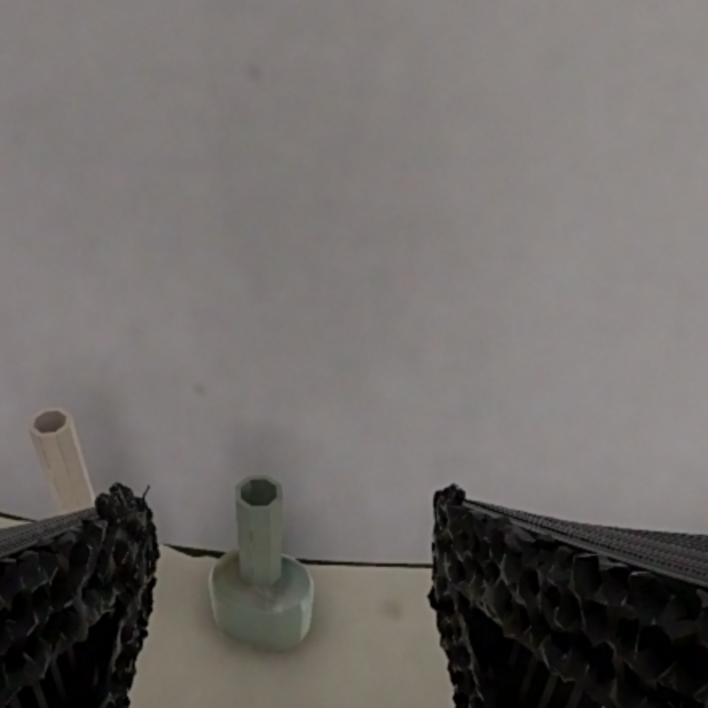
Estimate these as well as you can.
Prompt: I'd like the distance from the camera to the green nail polish bottle at (270, 601). Measure in cm.
Response: Its depth is about 15.3 cm.

Prompt: Are my fingertips within 3.4 cm of the nail polish bottle at (71, 482)? Write 1 for yes and 0 for no.
Response: 0

Prompt: How far above or below the gripper's pointing line does the green nail polish bottle at (270, 601) sit in the in-hand camera, in cm?
Response: Offset is 6.3 cm down.

Prompt: What's the left-right separation from the fingertips to the green nail polish bottle at (270, 601), in cm?
Response: Approximately 0.5 cm left.

